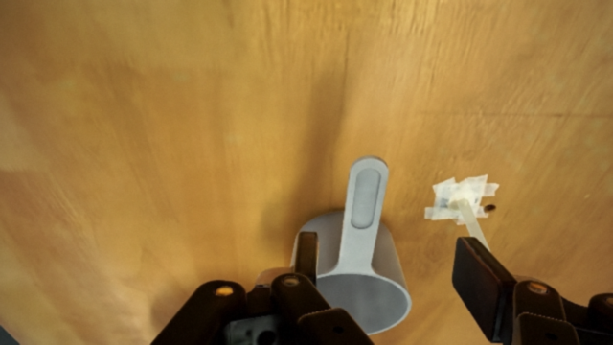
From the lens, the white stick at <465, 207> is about 0.279 m away.
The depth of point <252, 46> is 0.214 m.
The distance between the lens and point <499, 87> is 0.227 m.
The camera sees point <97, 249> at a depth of 0.337 m.
